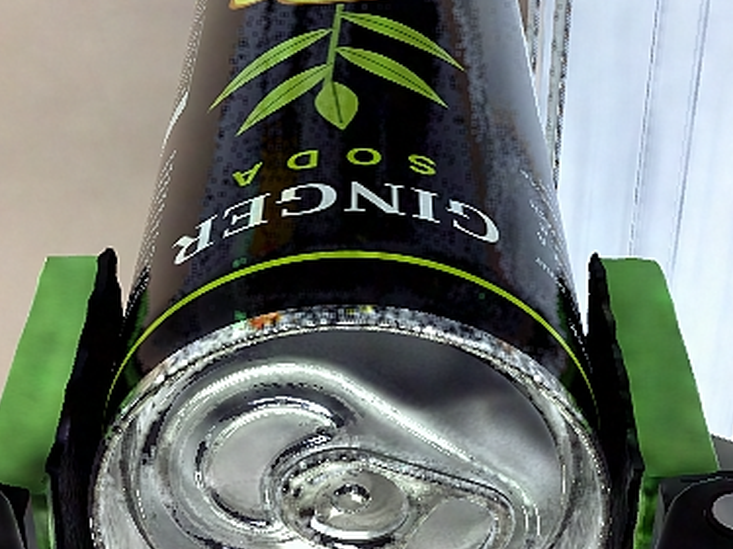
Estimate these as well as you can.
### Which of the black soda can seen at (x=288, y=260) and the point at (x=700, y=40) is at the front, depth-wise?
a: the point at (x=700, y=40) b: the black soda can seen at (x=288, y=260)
b: the black soda can seen at (x=288, y=260)

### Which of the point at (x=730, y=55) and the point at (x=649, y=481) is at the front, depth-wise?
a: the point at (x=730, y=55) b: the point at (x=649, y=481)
b: the point at (x=649, y=481)

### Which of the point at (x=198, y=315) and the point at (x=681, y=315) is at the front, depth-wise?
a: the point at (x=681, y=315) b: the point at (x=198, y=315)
b: the point at (x=198, y=315)

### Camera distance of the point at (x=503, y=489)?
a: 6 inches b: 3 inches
a: 6 inches

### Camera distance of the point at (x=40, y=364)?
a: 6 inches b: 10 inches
a: 6 inches

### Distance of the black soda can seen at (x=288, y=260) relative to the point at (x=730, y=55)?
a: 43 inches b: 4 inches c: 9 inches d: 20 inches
c: 9 inches

